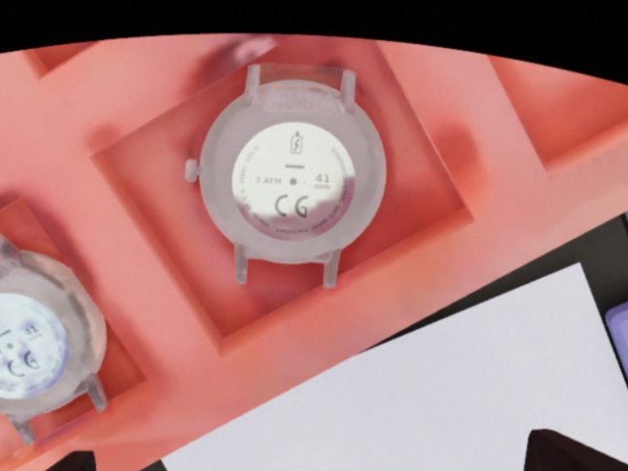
What's the camera depth reading for the spot at pixel x=426, y=342? Measure in centimetres. A rough figure will do.

~34 cm

Tell me the distance from the viewpoint to the spot at pixel x=37, y=320. Measure in centimetres. A rough figure will do.

~24 cm

Please report the distance between the lens and the spot at pixel x=418, y=248. Measure in centimetres. A rough figure will do.

~24 cm

Range to the spot at pixel x=132, y=215? Measure in centimetres. A rough figure will do.

~24 cm

What depth does the camera see the spot at pixel x=326, y=381 at? Measure in centimetres. A rough figure will do.

~34 cm

